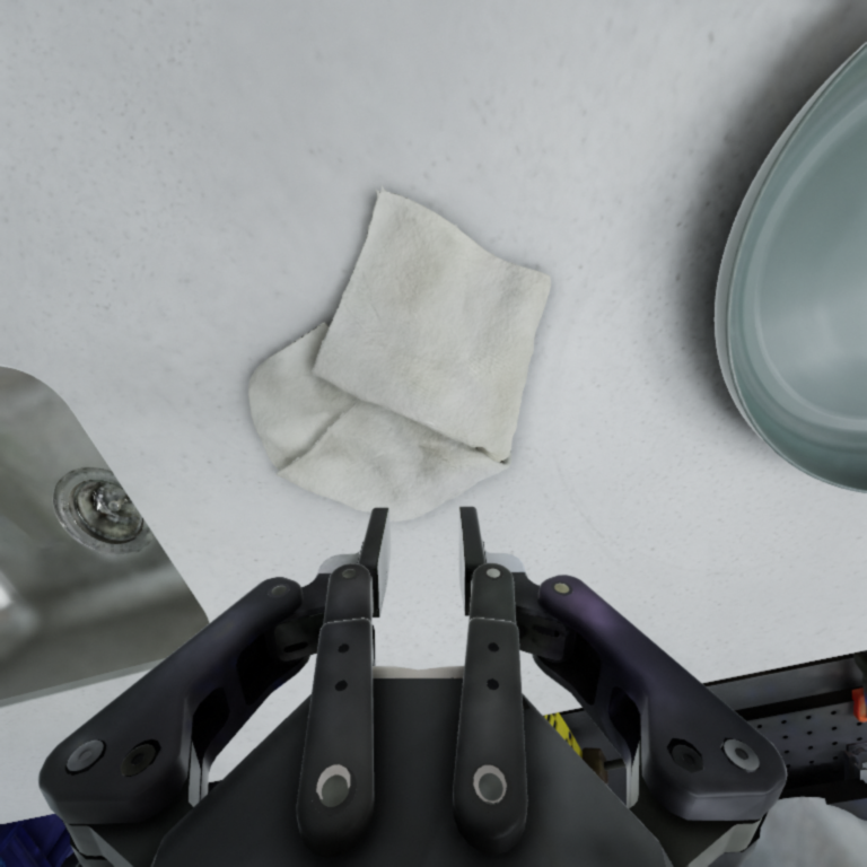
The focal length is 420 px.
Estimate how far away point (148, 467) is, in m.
0.293
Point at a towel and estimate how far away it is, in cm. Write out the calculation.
Position in the image: (414, 318)
Edge pixels: (336, 501), (477, 244)
Size in the image = sqrt((477 - 336)^2 + (501 - 244)^2) = 293 px
Actual size ≈ 18.4 cm
Depth = focal length * actual size / size in the image = 420 * 18.4 / 293 = 26.4 cm
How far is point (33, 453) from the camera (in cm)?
45.7
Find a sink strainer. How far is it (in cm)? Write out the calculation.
Position in the image: (106, 510)
Edge pixels: (86, 481), (124, 538)
Size in the image = sqrt((124 - 86)^2 + (538 - 481)^2) = 69 px
Actual size ≈ 7.8 cm
Depth = focal length * actual size / size in the image = 420 * 7.8 / 69 = 47.5 cm
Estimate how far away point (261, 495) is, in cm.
29.8
